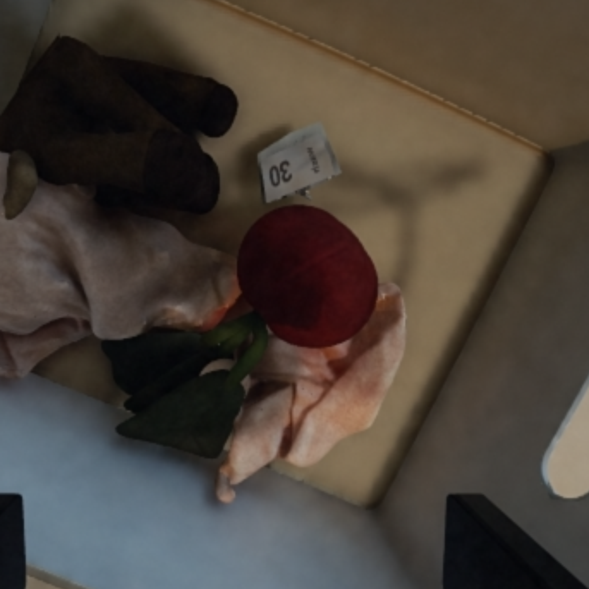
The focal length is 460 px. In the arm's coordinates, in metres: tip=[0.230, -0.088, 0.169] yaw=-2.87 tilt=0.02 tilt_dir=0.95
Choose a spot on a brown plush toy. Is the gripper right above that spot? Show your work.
Brown plush toy: pixel (43, 141)
Where the gripper would land: (235, 369)
Offset right in the image ~ -0.099 m
Offset up in the image ~ 0.119 m
Image right, in the arm's axes = (cos(yaw), sin(yaw)) = (cos(-2.87), sin(-2.87)) = (-0.963, -0.268)
Image up, in the arm's axes = (-sin(yaw), cos(yaw)) = (0.268, -0.963)
Move = offset right * image right + offset up * image up = -0.099 * (-0.963, -0.268) + 0.119 * (0.268, -0.963) = (0.127, -0.088) m
Target = tip + move = (0.230, -0.088) + (0.127, -0.088) = (0.357, -0.176) m
Distance to move = sqrt(0.127**2 + (-0.088)**2) = 0.155 m
Lined up (within 0.02 m)? 0.155 >= 0.02, so no
